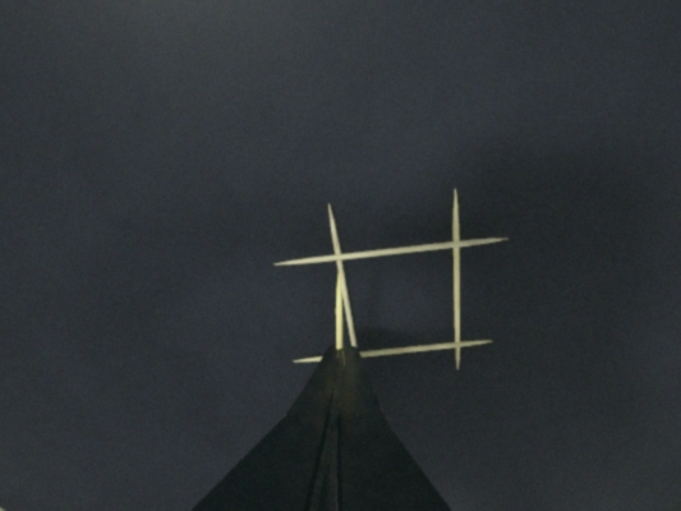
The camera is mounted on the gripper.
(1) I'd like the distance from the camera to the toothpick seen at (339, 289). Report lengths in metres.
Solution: 0.085
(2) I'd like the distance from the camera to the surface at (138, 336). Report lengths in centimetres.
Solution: 12.4
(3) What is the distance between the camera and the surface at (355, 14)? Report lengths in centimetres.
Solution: 7.7
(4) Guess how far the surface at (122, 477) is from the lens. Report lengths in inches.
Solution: 6.5
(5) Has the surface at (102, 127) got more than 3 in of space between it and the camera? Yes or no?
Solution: yes
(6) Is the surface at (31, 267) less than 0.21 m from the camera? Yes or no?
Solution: yes
